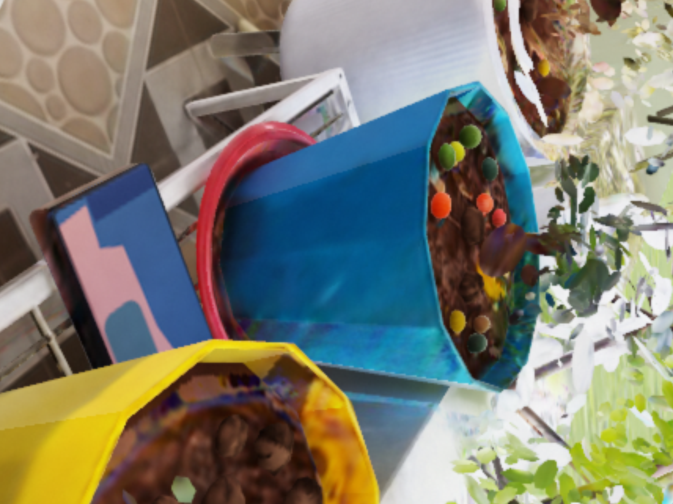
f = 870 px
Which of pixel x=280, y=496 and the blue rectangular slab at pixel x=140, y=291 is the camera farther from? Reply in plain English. Comparing pixel x=280, y=496 with the blue rectangular slab at pixel x=140, y=291, the object at greater depth is the blue rectangular slab at pixel x=140, y=291.
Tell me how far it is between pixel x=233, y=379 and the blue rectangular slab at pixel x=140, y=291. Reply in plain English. Measured in 3D, the distance from pixel x=233, y=379 to the blue rectangular slab at pixel x=140, y=291 is 134 millimetres.
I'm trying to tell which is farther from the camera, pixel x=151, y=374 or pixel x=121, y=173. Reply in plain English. Between pixel x=151, y=374 and pixel x=121, y=173, the one lying at greater depth is pixel x=121, y=173.
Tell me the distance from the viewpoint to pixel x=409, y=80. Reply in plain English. The distance from the camera to pixel x=409, y=80 is 751 millimetres.
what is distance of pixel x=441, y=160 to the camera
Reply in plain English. Relative to the camera, pixel x=441, y=160 sits at a depth of 547 millimetres.
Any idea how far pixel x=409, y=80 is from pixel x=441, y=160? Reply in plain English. The distance from pixel x=409, y=80 to pixel x=441, y=160 is 222 millimetres.
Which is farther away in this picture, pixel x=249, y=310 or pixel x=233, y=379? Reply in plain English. Of pixel x=249, y=310 and pixel x=233, y=379, the camera is farther from pixel x=249, y=310.
